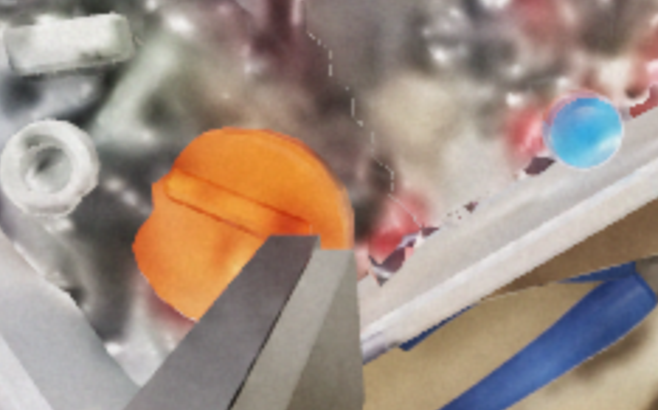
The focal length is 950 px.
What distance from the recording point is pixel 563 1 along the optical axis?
133 mm

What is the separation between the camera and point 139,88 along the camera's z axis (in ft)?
0.413

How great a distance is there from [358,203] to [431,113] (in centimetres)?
1.7

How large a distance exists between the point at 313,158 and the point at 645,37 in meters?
0.050

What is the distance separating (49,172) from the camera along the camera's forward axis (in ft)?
0.412

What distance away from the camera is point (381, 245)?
0.137 metres

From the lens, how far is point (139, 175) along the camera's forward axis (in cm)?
12.9

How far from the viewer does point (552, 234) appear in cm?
11.4

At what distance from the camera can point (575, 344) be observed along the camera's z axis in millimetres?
233

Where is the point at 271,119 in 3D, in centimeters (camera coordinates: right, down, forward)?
(-0.8, -1.2, 13.6)

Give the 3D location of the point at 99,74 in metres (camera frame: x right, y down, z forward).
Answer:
(-0.029, -0.017, 0.129)

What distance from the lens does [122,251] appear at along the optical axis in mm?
133

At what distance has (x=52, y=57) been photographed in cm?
12.6

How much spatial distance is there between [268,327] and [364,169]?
0.083 metres

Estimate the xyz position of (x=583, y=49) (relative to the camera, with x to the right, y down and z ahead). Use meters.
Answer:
(0.037, -0.023, 0.136)
